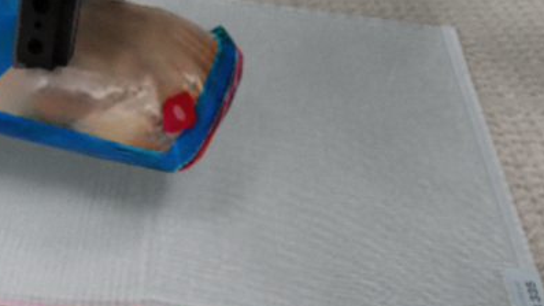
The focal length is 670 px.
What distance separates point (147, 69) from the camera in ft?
0.842

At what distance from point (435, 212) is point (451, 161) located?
0.038 m

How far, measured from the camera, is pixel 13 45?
260 mm

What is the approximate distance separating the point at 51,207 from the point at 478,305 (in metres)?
0.188

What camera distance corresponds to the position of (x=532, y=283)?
0.313m

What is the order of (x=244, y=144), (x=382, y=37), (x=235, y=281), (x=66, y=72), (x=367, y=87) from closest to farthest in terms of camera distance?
1. (x=66, y=72)
2. (x=235, y=281)
3. (x=244, y=144)
4. (x=367, y=87)
5. (x=382, y=37)

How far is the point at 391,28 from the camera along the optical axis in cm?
42.6

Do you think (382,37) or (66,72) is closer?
(66,72)

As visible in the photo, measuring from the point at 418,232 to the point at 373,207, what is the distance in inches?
0.89

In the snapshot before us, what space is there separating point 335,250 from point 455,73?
0.514ft

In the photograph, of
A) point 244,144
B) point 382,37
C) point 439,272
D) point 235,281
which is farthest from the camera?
point 382,37

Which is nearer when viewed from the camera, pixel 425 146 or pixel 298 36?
pixel 425 146

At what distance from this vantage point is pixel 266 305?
0.903 ft

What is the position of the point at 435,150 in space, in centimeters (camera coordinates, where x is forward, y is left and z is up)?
(35.9, -8.2, 0.1)

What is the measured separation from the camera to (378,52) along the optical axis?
0.407 m

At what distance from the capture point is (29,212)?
0.925 ft

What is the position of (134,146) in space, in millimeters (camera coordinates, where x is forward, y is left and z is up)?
(253, 52, 3)

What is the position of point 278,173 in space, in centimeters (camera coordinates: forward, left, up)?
(32.7, -0.3, -1.0)

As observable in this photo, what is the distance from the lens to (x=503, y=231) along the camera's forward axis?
331 millimetres

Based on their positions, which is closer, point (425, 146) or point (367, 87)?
point (425, 146)

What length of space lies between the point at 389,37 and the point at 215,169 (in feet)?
0.517

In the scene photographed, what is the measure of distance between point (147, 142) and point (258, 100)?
0.375 feet

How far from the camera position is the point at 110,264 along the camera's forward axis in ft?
0.892
